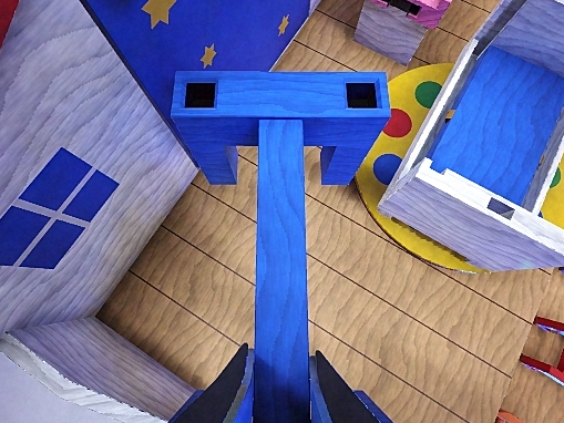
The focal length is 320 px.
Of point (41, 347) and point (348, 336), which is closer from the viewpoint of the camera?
point (41, 347)

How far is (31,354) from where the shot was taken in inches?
4.48

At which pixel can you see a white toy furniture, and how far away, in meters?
[400, 31], 0.188 meters

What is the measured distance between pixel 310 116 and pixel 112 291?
0.483 ft

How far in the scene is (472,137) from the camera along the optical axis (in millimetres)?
160

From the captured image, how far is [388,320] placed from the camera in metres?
0.173

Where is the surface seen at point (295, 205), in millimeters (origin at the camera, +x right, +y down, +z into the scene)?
(4, -2, 93)

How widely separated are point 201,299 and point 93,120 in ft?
0.358

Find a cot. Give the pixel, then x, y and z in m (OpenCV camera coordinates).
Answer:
(560, 51), at (0.137, -0.079, 0.158)

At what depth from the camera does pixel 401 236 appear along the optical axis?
0.585 feet

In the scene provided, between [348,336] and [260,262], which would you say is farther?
[348,336]

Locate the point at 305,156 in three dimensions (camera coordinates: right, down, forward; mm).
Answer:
(14, -34, 194)

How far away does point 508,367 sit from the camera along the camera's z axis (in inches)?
6.65

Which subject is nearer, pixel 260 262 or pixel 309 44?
pixel 260 262

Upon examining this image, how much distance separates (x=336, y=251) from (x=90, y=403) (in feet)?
0.419

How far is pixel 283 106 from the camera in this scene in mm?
99

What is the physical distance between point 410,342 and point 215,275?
0.360 ft

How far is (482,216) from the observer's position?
12.1 cm

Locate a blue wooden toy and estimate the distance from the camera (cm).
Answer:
(346,130), 10.7 cm

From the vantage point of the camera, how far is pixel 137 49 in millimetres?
99
